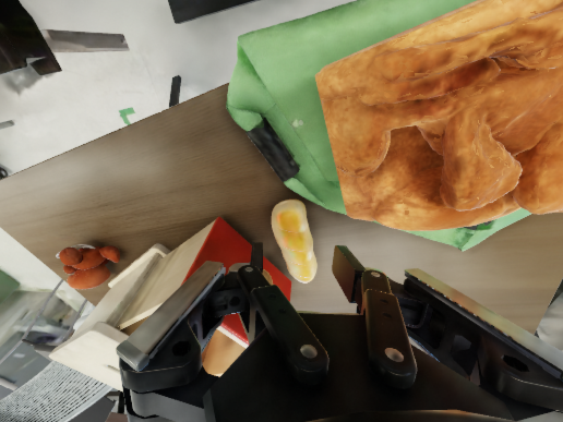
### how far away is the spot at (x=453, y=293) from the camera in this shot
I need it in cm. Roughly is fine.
11

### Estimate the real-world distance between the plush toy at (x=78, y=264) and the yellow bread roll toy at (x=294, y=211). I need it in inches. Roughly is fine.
11

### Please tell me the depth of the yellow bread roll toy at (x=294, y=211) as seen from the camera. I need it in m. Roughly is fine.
0.20

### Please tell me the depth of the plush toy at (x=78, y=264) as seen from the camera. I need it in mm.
256

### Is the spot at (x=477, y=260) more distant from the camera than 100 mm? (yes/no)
yes

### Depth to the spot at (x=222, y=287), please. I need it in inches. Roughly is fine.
4

